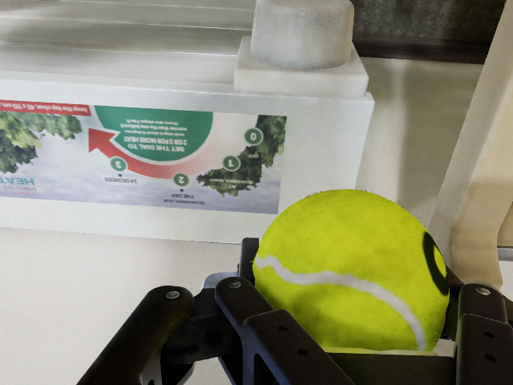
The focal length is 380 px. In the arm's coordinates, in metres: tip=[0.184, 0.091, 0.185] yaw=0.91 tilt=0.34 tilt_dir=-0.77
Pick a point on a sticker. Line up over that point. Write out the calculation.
Sticker: at (161, 175)
Going straight down, the gripper lands at: (316, 151)
Offset right in the image ≈ -0.103 m
Offset up in the image ≈ -0.023 m
Image right, in the arm's axes = (cos(yaw), sin(yaw)) = (cos(0.91), sin(0.91)) = (0.614, 0.790)
Image up, in the arm's axes = (-sin(yaw), cos(yaw)) = (-0.790, 0.614)
Move = offset right × image right + offset up × image up = -0.103 × (0.614, 0.790) + (-0.023) × (-0.790, 0.614) = (-0.045, -0.095) m
Target = tip + move = (0.184, 0.091) + (-0.045, -0.095) = (0.139, -0.004) m
Length of the move = √((-0.045)² + (-0.095)²) = 0.105 m
Lined up before the move (within 0.02 m)? 0.105 ≥ 0.02, so no
